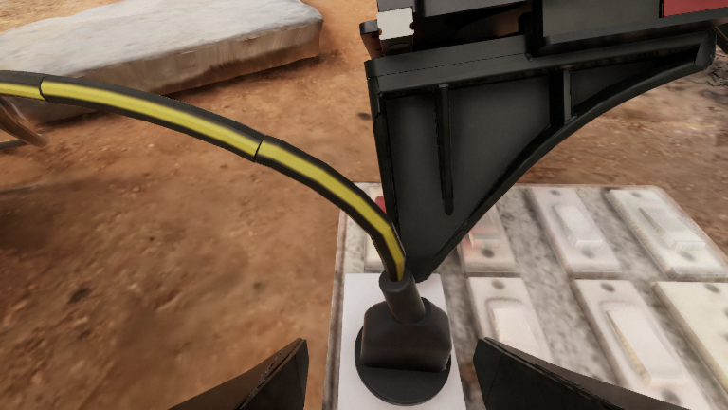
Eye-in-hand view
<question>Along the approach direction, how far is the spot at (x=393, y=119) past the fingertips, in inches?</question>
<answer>About 2.2 in along the axis.</answer>
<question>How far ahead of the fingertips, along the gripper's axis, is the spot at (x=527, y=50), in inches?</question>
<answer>Around 1.6 in to go.</answer>
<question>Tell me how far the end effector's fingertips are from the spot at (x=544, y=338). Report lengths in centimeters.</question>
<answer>The fingertips are 6.8 cm from the spot at (x=544, y=338).</answer>
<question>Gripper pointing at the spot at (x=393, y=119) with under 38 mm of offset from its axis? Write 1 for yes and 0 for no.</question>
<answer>0</answer>
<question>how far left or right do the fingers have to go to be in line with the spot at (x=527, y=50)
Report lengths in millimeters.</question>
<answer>Around 40 mm right.</answer>
